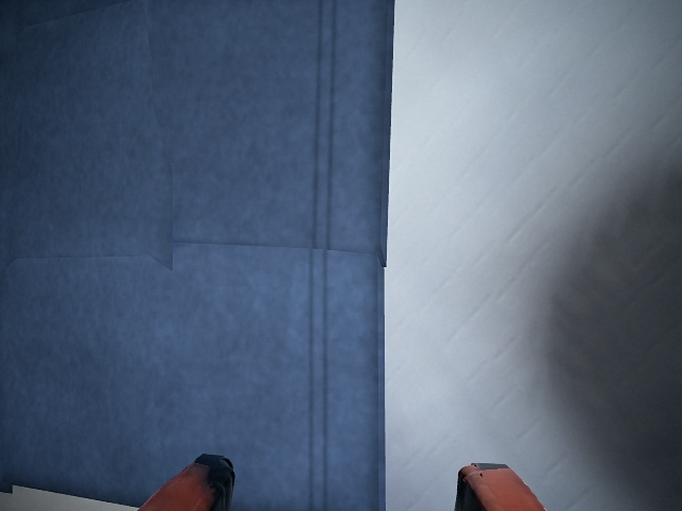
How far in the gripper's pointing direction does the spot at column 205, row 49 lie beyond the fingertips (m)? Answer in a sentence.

Looking down the gripper's axis, the fingertips are behind the spot at column 205, row 49 by 0.082 m.

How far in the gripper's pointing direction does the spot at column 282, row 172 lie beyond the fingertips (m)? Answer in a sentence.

Looking down the gripper's axis, the fingertips are behind the spot at column 282, row 172 by 0.067 m.

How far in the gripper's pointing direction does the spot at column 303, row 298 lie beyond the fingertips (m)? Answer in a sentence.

Looking down the gripper's axis, the fingertips are behind the spot at column 303, row 298 by 0.058 m.

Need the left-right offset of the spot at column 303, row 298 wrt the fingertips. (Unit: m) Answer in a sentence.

In the left-right direction, the spot at column 303, row 298 is displaced from the claw by 0.011 m to the left.

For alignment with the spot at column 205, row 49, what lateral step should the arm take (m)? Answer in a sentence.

Lining my fingers up with the spot at column 205, row 49 takes a sideways move of 0.038 m to the left.

